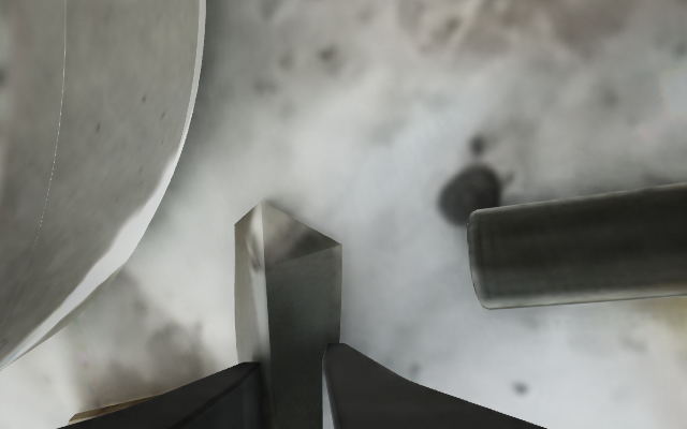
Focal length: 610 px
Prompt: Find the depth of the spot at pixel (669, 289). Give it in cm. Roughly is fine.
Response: 6 cm.

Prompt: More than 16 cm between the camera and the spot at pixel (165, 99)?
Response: No.

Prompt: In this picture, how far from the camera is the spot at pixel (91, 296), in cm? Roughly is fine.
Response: 7 cm.

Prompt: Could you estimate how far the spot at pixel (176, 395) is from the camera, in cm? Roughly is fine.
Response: 6 cm.

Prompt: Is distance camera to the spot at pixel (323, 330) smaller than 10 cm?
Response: Yes.

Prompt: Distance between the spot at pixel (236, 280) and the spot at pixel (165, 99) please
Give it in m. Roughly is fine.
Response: 0.03 m.

